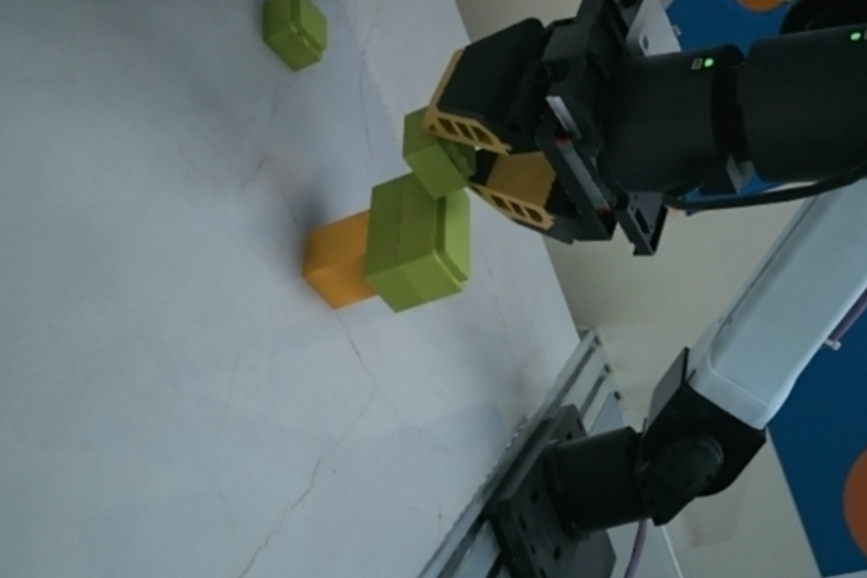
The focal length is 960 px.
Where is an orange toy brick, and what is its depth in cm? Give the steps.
Position in the image: (337, 253)
Opposite edges: (333, 221), (342, 306)
Span in the image = sqrt((342 - 333)^2 + (306 - 221)^2) = 85 px
Physical span: about 4.5 cm
Distance = focal length * physical span / span in the image = 960 * 4.5 / 85 = 50.8 cm
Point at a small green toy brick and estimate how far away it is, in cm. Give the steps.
Position in the image: (434, 162)
Opposite edges: (409, 113), (465, 187)
Span in the image = sqrt((465 - 409)^2 + (187 - 113)^2) = 93 px
Physical span: about 4.5 cm
Distance = focal length * physical span / span in the image = 960 * 4.5 / 93 = 46.5 cm
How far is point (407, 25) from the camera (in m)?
0.766
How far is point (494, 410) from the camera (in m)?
0.670
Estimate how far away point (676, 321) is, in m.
0.950
